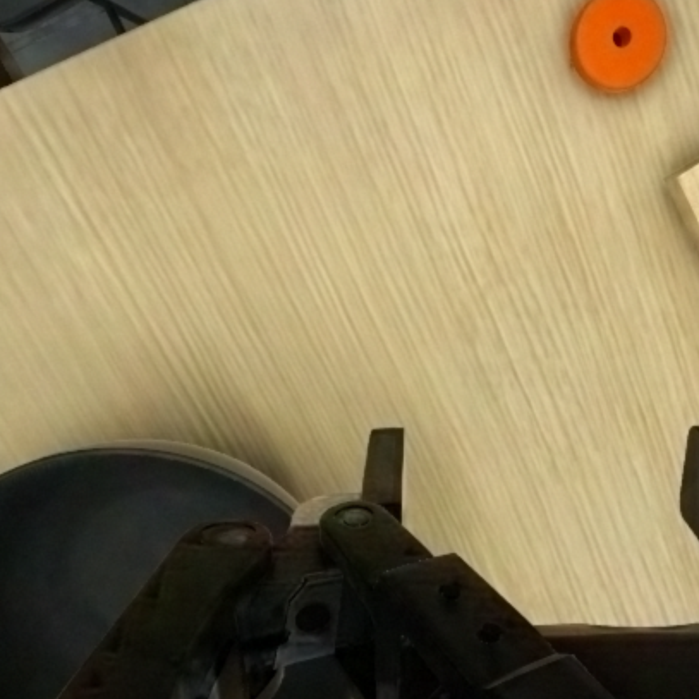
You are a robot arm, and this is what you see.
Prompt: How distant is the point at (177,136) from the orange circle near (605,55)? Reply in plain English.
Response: Close to 7 inches.

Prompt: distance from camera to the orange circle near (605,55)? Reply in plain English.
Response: The depth is 12 inches.

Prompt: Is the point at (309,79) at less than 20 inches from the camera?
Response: Yes

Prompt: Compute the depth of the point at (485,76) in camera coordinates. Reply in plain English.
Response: Around 12 inches.

